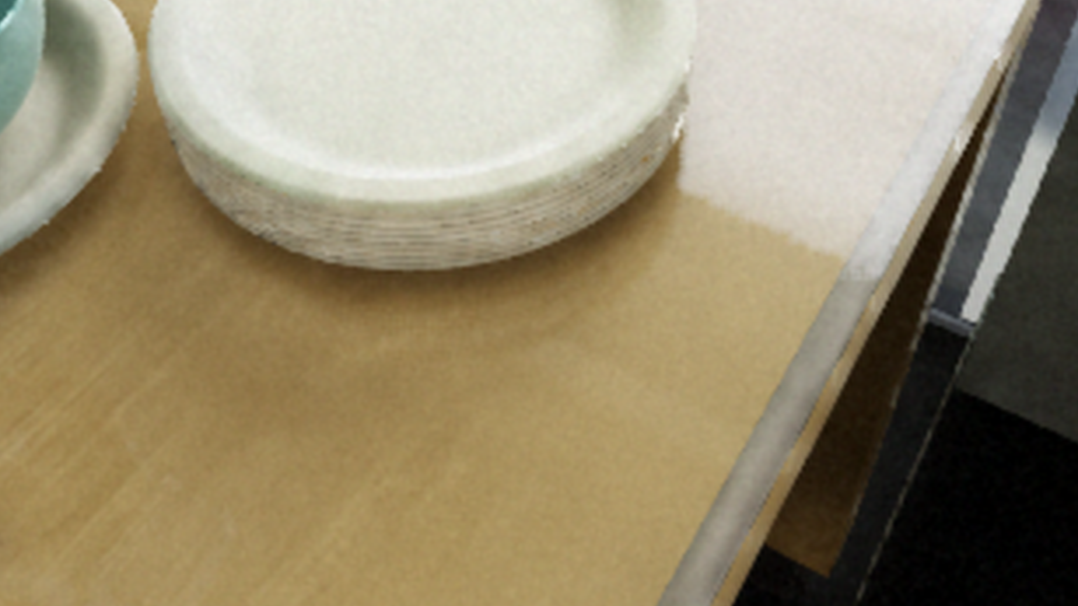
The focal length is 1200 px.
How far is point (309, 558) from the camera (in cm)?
38.3
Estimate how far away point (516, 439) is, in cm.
41.3
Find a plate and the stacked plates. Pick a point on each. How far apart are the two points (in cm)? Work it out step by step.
Plate: pixel (530, 50), depth ≈ 50.3 cm
Stacked plates: pixel (288, 222), depth ≈ 43.9 cm
Difference in the image plane ≈ 11.0 cm
Depth difference = 50.3 - 43.9 = 6.4 cm
Straight-line distance = √(difference in the image plane² + depth difference²) = √(11.0² + 6.4²) = 12.7 cm
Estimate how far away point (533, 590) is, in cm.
37.6
